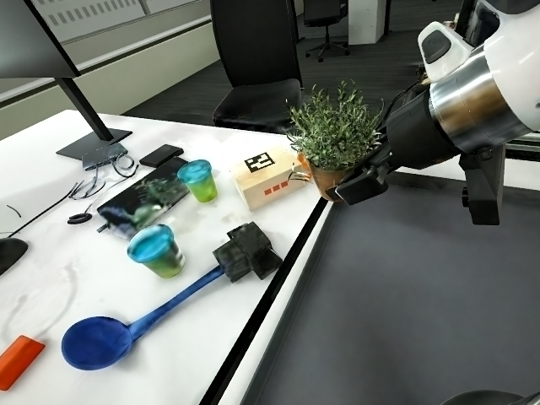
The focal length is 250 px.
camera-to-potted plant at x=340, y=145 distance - 31 cm
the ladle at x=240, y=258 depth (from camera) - 40 cm
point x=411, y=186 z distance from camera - 47 cm
